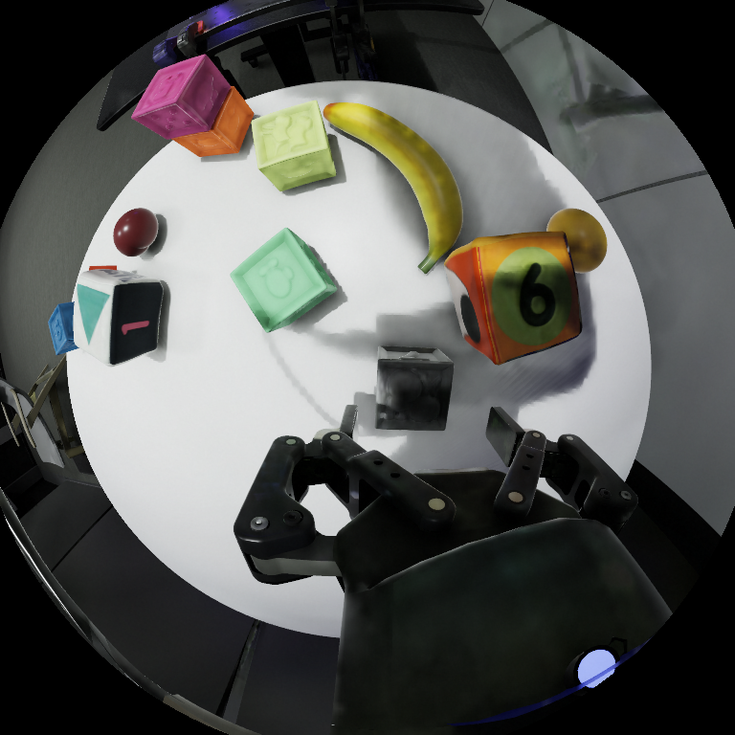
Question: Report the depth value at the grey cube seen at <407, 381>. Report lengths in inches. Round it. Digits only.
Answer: 7

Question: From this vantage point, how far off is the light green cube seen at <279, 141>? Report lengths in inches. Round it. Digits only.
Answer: 6

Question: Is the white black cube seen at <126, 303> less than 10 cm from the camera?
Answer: no

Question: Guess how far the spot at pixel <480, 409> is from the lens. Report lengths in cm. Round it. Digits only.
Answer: 25

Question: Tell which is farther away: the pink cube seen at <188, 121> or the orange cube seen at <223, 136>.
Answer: orange cube

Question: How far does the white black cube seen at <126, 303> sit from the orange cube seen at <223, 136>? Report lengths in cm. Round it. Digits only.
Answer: 17

